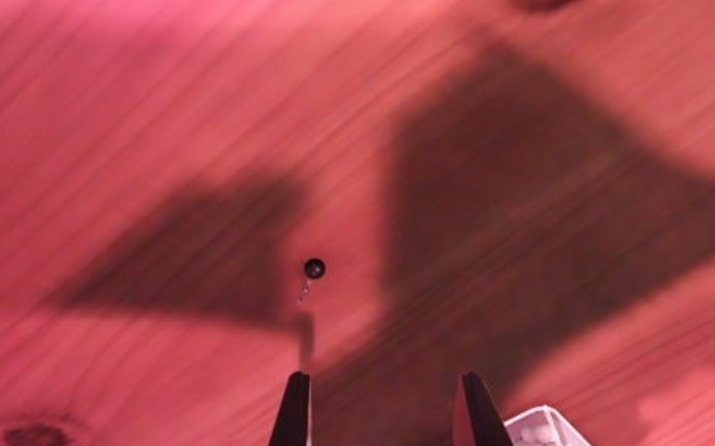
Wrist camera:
Relative to the camera, the surface at column 230, row 247 sits at a depth of 13.5 centimeters.
Relative to the camera, the surface at column 537, row 250 sits at a depth of 14.1 centimeters.
Relative to the camera, the surface at column 673, row 134 sits at a depth of 12.7 centimeters.
Relative to the camera, the surface at column 642, row 73 sits at a depth of 11.9 centimeters.
Relative to the camera, the surface at column 564, row 28 sits at a depth of 11.3 centimeters.
Relative to the camera, the surface at column 598, row 312 sits at a depth of 15.2 centimeters.
